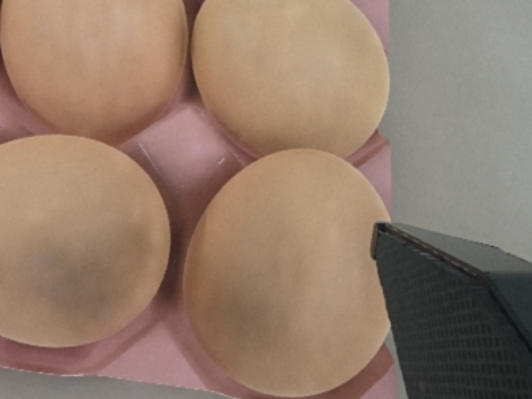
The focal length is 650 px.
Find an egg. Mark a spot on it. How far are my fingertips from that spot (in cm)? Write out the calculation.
Where the fingertips would meet: pixel (161, 236), depth ≈ 9.4 cm
Egg: pixel (302, 323), depth ≈ 11.1 cm
Ahead = object depth − fingertip depth = 11.1 − 9.4 = 1.7 cm
Right of the fingertips ≈ 2.4 cm
Down from the fingertips ≈ 1.7 cm
Distance = √(ahead² + right² + down²) = √(1.7² + 2.4² + 1.7²) = 3.4 cm
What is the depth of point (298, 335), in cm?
11.1
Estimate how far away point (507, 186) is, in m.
0.180
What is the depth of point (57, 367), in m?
0.131
